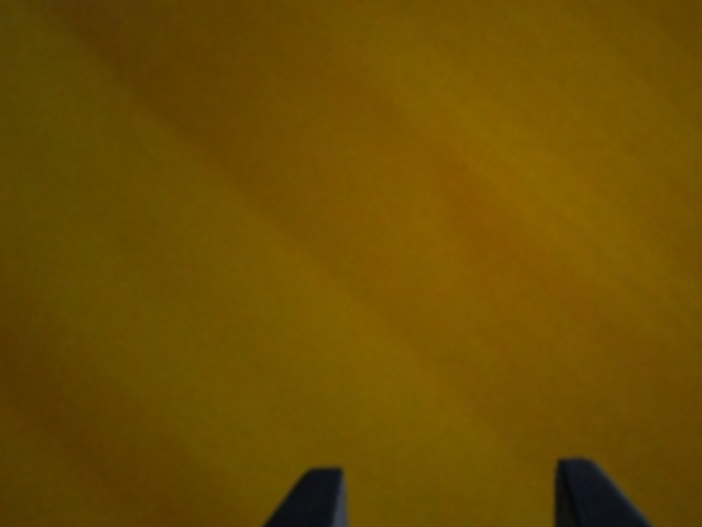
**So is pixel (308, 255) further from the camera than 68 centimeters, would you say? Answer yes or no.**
no

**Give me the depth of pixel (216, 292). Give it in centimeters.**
31.4

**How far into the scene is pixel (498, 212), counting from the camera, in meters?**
0.313

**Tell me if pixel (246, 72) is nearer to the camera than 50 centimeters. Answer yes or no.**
yes

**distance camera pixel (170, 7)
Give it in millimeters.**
329

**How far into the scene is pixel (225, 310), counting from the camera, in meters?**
0.313

